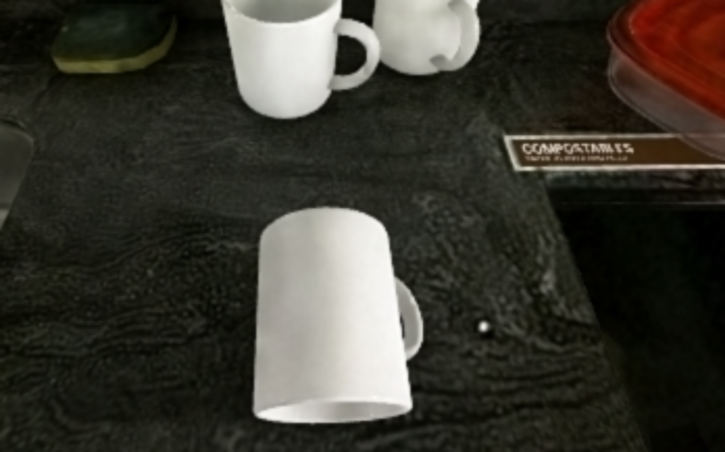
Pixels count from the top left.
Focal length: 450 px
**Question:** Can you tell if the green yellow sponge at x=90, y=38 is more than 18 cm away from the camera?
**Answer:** yes

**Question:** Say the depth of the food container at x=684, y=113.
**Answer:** 33.4 cm

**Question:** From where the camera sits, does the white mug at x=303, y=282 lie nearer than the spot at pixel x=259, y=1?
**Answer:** yes

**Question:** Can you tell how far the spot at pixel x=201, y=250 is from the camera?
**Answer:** 27.4 cm

